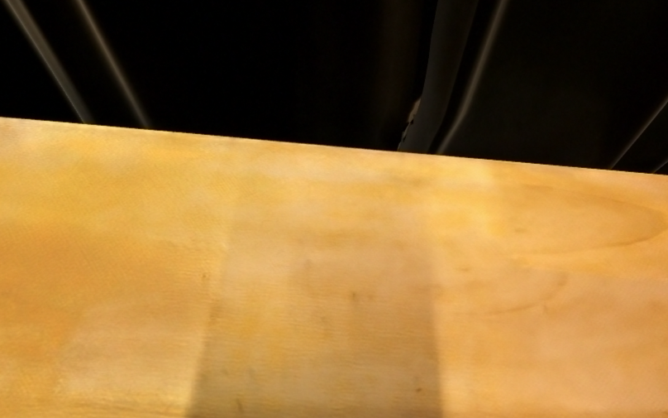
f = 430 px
[request] The spot at x=254, y=3 and the spot at x=126, y=350: which one is nearer to the camera? Return JSON.
[reply] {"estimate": "spot at x=126, y=350"}
[request] How far back from the lens is the spot at x=271, y=363 in centimetres? Return JSON.
[reply] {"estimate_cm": 17.5}
[request] What's the depth to the spot at x=221, y=228 in centimetres? Return JSON.
[reply] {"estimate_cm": 21.2}
